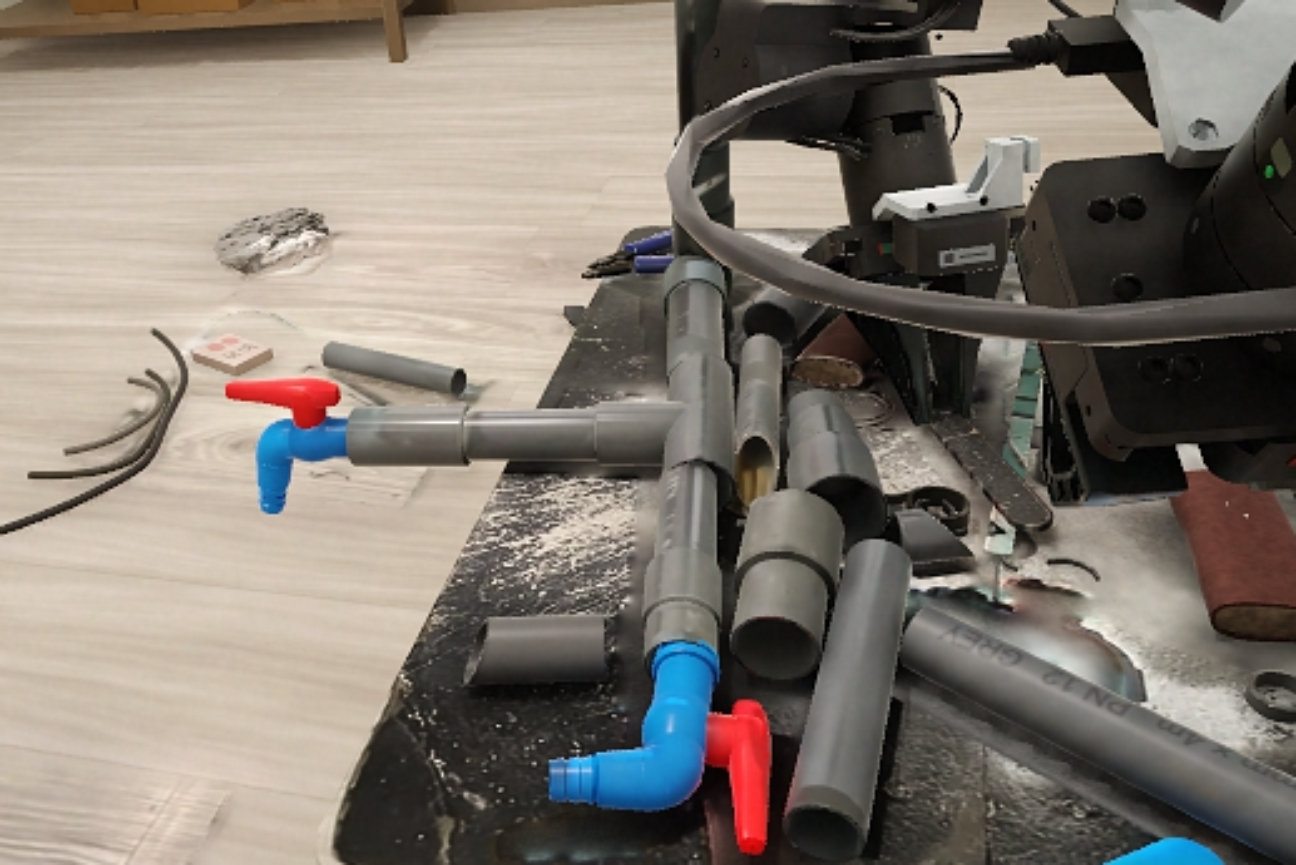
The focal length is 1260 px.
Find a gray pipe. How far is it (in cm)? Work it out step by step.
Location: (846, 760)
Edges: (814, 693), (889, 707)
Size in pixels = √((889 - 814)² + (707 - 693)²) = 76 px
True size ≈ 2.7 cm
Depth = focal length × true size / size in pixels = 1260 × 2.7 / 76 = 44.8 cm
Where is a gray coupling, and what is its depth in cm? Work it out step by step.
Location: (783, 570)
Edges: (734, 579), (837, 592)
Size in pixels = √((837 - 734)² + (592 - 579)²) = 104 px
True size ≈ 4.1 cm
Depth = focal length × true size / size in pixels = 1260 × 4.1 / 104 = 49.7 cm
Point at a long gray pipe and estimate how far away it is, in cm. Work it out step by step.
Location: (993, 685)
Edges: (1094, 764), (1126, 699)
Size in pixels = √((1126 - 1094)² + (764 - 699)²) = 72 px
True size ≈ 2.5 cm
Depth = focal length × true size / size in pixels = 1260 × 2.5 / 72 = 43.8 cm
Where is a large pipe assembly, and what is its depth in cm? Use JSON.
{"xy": [437, 435], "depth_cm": 65.5}
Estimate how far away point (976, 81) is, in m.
2.020
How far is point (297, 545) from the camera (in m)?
1.081
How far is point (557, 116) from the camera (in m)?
2.089
